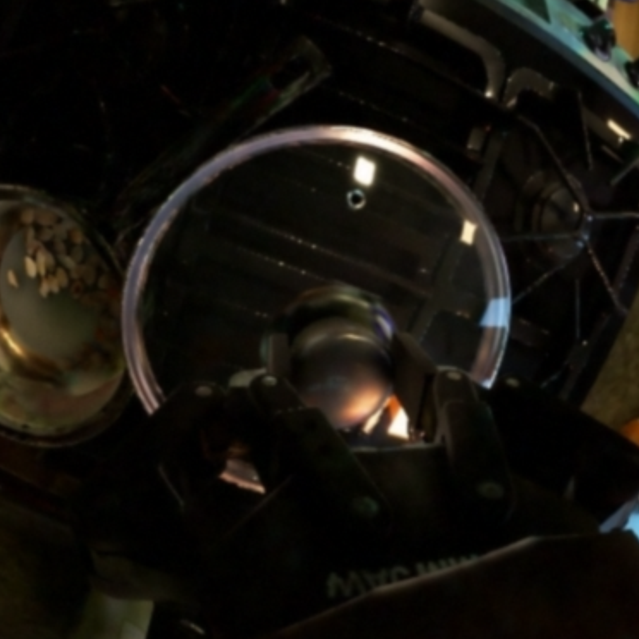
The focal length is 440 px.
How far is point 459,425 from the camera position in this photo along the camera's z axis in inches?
3.84

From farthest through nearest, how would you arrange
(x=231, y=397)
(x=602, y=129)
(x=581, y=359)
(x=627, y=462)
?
(x=581, y=359) > (x=602, y=129) > (x=231, y=397) > (x=627, y=462)

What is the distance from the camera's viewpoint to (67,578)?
0.280m

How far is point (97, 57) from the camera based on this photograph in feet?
0.902

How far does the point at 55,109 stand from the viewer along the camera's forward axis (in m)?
0.309

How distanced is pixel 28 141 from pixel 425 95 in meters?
0.352

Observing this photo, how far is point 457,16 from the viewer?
32.5 cm

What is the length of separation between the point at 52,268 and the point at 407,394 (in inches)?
11.14

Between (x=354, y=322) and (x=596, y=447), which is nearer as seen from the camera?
(x=596, y=447)

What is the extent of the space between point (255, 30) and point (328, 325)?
291 mm

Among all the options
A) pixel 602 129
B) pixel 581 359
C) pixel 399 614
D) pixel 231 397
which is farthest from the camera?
pixel 581 359

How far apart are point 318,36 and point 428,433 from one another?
1.097ft

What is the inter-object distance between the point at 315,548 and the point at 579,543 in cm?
4.5

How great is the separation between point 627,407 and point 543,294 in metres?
0.264

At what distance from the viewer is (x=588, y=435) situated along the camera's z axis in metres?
0.098

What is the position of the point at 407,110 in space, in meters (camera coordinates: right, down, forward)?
(0.083, -0.181, 0.351)

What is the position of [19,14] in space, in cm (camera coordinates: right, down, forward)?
(-25.5, -26.9, 25.0)

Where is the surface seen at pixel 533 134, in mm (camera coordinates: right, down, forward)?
(187, -150, 320)

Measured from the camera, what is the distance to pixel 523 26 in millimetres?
332

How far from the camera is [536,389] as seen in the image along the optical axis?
12.3 centimetres

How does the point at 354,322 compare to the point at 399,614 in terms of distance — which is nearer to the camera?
the point at 399,614

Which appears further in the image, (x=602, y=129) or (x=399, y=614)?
(x=602, y=129)

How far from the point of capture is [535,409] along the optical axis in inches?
4.53
